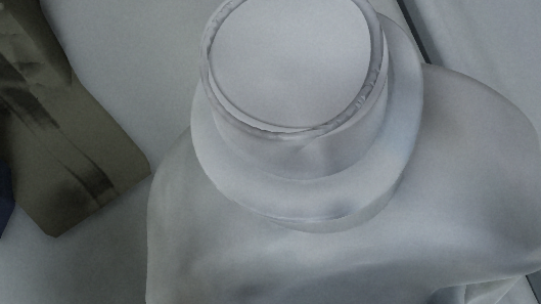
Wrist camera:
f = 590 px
How far are the gripper fingertips from the laundry detergent bottle at pixel x=337, y=264?
Looks like 6.7 centimeters.
If the gripper moves 3 centimeters in the direction it points, is it still short of the surface at x=306, y=52, or not?
Yes.
Do you know how far the fingertips are from the surface at x=373, y=298?
The fingertips are 9.6 centimeters from the surface at x=373, y=298.
